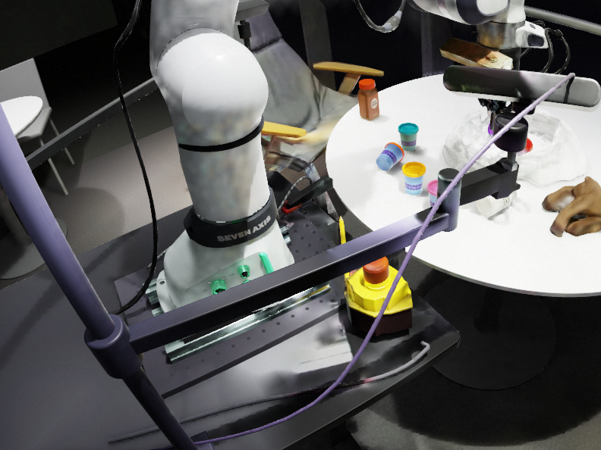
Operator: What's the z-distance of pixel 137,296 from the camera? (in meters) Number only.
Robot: 0.711
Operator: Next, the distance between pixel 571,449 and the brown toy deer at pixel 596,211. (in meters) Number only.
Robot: 0.803
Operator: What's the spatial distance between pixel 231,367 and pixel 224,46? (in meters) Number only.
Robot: 0.442
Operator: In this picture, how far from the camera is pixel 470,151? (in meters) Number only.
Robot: 1.056
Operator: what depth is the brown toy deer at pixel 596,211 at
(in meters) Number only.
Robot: 0.766
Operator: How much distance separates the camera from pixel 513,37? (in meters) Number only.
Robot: 0.679
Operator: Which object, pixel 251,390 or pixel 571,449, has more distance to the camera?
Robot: pixel 571,449
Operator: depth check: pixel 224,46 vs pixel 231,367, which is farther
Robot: pixel 231,367
